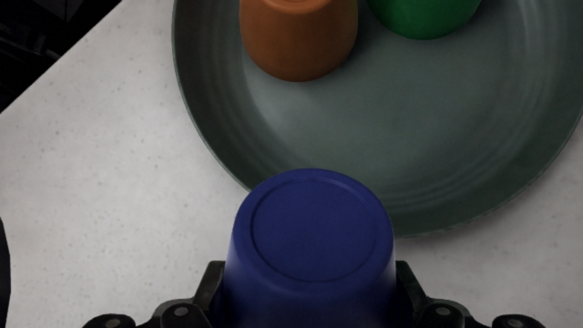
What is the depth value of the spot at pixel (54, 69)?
12.2 in
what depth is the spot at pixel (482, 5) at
11.6 in
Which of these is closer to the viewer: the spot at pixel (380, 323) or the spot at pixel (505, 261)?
the spot at pixel (380, 323)
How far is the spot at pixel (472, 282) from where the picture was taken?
11.3 in
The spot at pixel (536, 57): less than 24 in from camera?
yep
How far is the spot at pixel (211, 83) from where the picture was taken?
11.5 in
